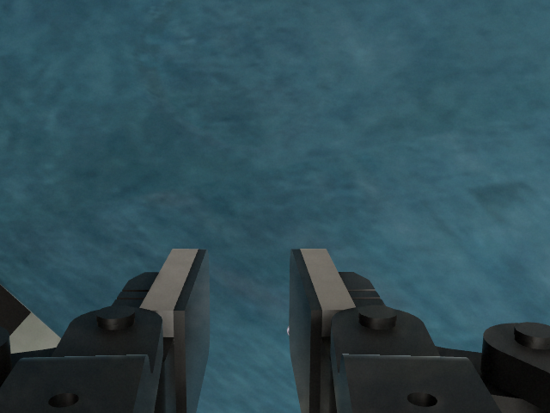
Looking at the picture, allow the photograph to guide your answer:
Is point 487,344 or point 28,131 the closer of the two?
point 487,344

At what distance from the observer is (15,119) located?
27.1 cm

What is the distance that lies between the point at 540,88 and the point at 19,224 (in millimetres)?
231

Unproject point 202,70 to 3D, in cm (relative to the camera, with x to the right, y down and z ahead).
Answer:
(-3.0, -5.7, 27.1)

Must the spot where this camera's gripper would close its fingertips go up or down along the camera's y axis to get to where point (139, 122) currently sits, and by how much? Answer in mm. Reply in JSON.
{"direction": "up", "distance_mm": 55}

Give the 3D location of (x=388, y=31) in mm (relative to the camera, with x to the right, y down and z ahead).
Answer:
(47, -72, 271)

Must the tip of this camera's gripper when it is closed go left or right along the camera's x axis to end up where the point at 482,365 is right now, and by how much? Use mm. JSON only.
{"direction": "right", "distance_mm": 31}

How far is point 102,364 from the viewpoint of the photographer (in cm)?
6.1

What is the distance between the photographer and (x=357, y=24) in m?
0.270

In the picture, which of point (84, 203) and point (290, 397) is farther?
point (290, 397)

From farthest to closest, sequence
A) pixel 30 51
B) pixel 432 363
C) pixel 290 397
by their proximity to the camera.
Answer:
pixel 290 397 → pixel 30 51 → pixel 432 363

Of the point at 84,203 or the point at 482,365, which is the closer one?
the point at 482,365

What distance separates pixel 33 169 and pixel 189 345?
7.99 inches

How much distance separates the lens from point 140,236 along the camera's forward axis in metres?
0.283

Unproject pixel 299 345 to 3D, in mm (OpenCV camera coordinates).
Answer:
(4, 23, 110)

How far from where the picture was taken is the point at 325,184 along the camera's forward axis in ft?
0.927

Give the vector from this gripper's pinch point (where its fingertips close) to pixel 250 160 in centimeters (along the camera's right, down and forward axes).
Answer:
(-0.6, -3.9, 15.6)

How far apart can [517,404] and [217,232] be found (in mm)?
215

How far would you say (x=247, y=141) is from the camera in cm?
27.7

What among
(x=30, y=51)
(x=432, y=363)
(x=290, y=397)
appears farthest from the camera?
(x=290, y=397)

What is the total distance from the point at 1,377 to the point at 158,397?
0.019 meters

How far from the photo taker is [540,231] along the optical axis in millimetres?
291

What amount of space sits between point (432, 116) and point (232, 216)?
95 millimetres

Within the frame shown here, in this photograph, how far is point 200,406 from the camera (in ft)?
0.986

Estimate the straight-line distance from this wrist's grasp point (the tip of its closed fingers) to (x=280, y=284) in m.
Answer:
0.168

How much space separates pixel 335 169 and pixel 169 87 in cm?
7.8

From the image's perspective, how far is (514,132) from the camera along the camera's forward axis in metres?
0.282
